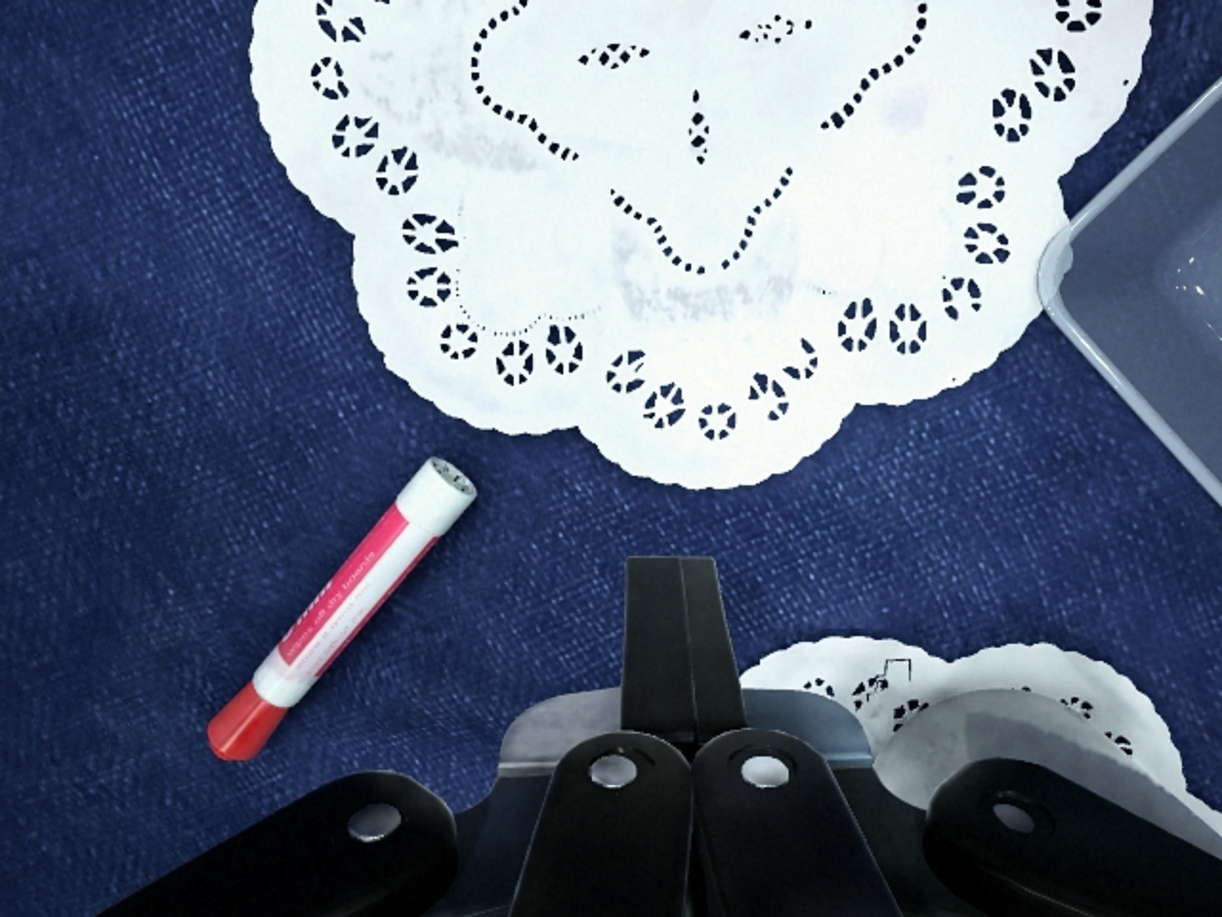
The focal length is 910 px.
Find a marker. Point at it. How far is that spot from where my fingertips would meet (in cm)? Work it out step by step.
Where the fingertips would meet: pixel (669, 625), depth ≈ 12.1 cm
Marker: pixel (337, 616), depth ≈ 27.7 cm
Forward = object depth - fingertip depth = 27.7 - 12.1 = 15.6 cm
Right of the fingertips ≈ -9.5 cm
Down from the fingertips ≈ 2.6 cm
Total distance = √(forward² + right² + down²) = √(15.6² + (-9.5)² + 2.6²) = 18.4 cm
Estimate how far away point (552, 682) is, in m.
0.295
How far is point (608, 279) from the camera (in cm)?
27.3
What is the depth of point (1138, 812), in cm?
21.4
